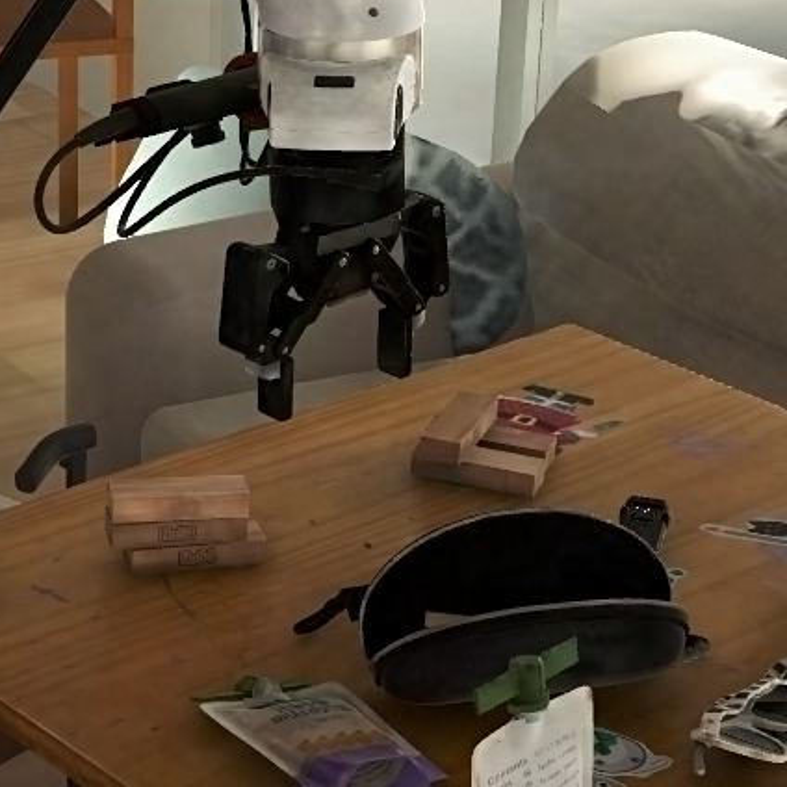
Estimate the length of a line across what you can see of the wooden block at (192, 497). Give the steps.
Actual size ≈ 7.7 cm
Opposite edges: (107, 501), (248, 495)
Apparent size = √((248 - 107)² + (501 - 495)²) = 141 px
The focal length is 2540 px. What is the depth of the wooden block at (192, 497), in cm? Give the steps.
Depth = focal length · actual size / apparent size = 2540 · 7.7 / 141 = 138.7 cm
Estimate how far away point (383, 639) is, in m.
1.29
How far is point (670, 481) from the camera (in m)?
1.51
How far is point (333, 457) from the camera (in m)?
1.53
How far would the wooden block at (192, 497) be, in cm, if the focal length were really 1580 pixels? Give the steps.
Depth = focal length · actual size / apparent size = 1580 · 7.7 / 141 = 86.3 cm
